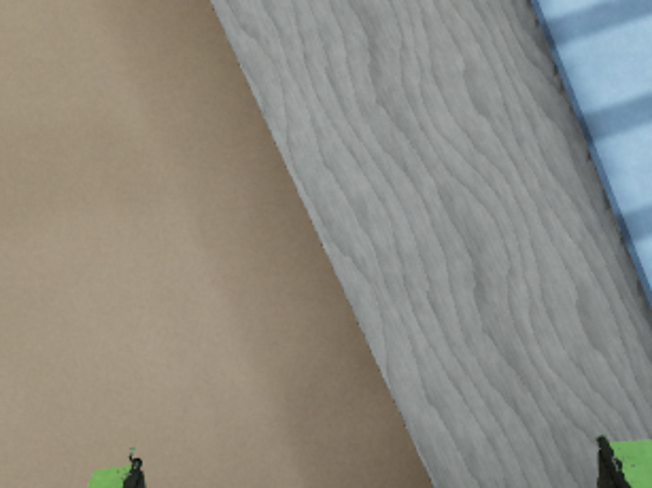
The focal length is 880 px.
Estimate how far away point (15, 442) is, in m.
0.316
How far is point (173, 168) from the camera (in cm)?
33.0
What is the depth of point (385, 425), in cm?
30.3
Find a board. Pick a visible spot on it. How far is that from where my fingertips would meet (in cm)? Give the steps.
Where the fingertips would meet: at (372, 467), depth ≈ 15.3 cm
Board: at (474, 312), depth ≈ 21.9 cm
Forward = object depth - fingertip depth = 21.9 - 15.3 = 6.6 cm
Right of the fingertips ≈ 2.9 cm
Down from the fingertips ≈ -1.5 cm
Straight-line distance = sqrt(forward^2 + right^2 + down^2) = sqrt(6.6^2 + 2.9^2 + (-1.5)^2) = 7.4 cm
